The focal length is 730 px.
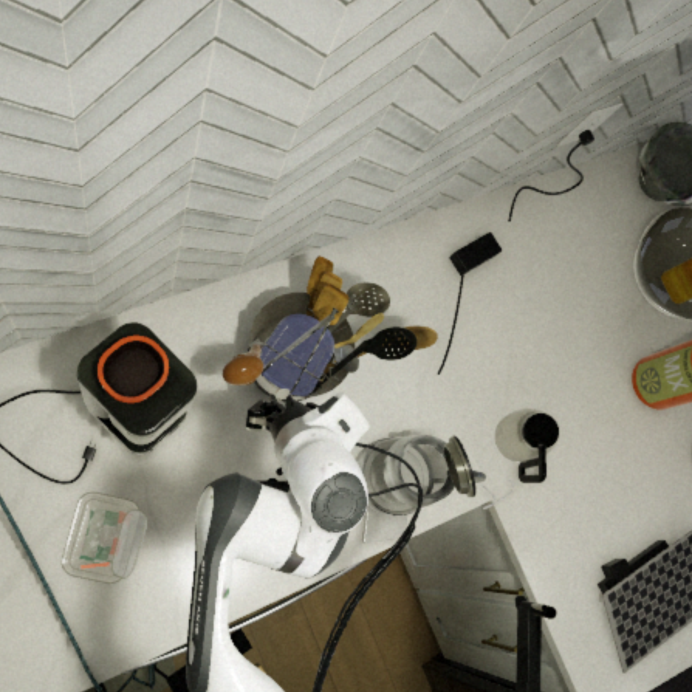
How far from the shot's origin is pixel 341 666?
7.429 feet

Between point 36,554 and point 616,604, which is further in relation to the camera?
point 616,604

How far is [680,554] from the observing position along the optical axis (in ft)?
5.263

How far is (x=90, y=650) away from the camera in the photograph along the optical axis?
1256 millimetres

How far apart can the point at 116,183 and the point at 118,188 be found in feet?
0.042

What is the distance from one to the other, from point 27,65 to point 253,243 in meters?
0.736

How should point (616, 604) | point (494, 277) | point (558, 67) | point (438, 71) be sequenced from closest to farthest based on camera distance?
point (438, 71), point (558, 67), point (616, 604), point (494, 277)

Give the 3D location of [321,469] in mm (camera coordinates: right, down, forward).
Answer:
(-29, 144, 838)

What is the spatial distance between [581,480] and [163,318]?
96.5cm

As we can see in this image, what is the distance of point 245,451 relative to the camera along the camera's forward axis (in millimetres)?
1433

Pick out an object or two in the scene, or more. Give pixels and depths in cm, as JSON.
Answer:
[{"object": "chequered board", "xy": [650, 604], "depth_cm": 156.9}, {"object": "dark round container", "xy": [689, 171], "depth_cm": 187.6}, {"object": "slotted spoon", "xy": [378, 349], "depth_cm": 126.8}]

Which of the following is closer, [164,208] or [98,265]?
[164,208]

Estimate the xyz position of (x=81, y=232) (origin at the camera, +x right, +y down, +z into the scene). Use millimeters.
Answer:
(-374, -159, 1021)

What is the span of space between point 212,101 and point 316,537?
520 millimetres

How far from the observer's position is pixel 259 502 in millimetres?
858

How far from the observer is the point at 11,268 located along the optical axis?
1030 mm

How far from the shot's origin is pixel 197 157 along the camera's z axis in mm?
962

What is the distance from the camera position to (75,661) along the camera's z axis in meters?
1.244
